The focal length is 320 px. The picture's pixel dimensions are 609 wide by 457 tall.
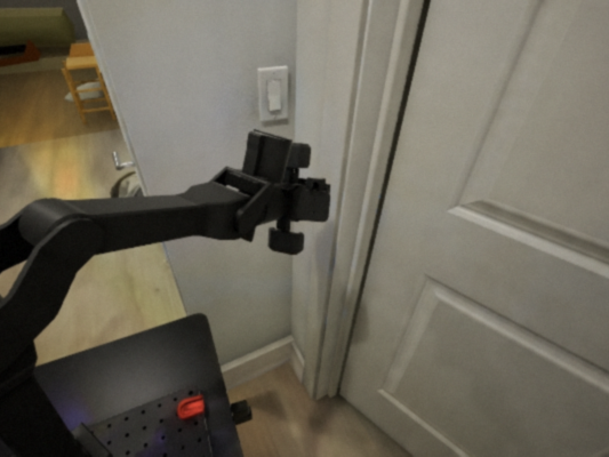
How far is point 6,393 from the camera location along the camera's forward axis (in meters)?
0.230

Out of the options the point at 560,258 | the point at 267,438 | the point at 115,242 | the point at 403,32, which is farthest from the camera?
the point at 267,438

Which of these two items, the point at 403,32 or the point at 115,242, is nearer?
the point at 115,242

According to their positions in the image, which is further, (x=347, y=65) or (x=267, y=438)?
(x=267, y=438)

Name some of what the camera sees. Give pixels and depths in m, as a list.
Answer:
- light switch (274, 104): 0.725 m

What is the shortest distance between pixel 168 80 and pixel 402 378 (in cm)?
101.2

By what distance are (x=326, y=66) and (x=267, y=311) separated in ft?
2.846

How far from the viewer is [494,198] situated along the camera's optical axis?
22.53 inches

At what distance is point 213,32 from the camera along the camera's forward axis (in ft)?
1.949

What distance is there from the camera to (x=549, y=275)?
1.887 feet

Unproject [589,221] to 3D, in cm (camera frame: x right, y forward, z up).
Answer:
(42.7, 50.0, 1.1)

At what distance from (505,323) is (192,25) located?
84.2 centimetres

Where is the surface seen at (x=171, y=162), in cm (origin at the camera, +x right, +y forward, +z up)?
(-29.0, 69.8, 14.3)

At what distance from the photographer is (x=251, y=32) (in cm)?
62.6

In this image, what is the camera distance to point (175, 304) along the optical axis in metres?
1.663

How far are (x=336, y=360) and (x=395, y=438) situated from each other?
1.276 ft

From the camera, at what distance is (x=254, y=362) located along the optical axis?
1.316 metres

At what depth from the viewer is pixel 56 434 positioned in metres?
0.282
